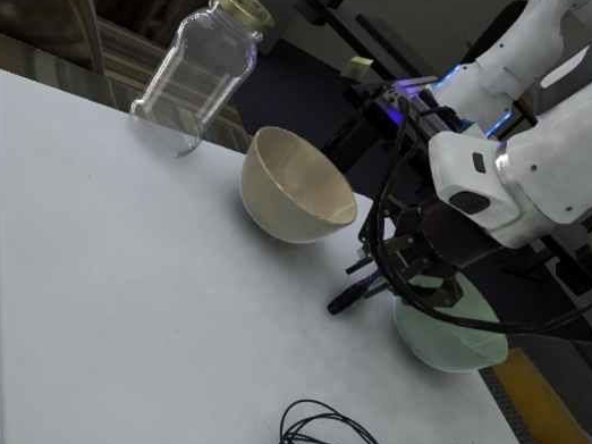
What is the width of the beige bowl at <279, 177>? Answer in centimetres. Just the number.
Answer: 13.0
Tell me how wide the clear jar at <228, 59> is. Answer in centimetres. Just the number.
Answer: 7.9
Which has the lower depth value, the black utensil at <363, 286> or the gold lid at <254, 17>?
Answer: gold lid
What would a ruler say the clear jar at <228, 59> is, lengthwise? Answer in centimetres. Just the number.
Answer: 16.0
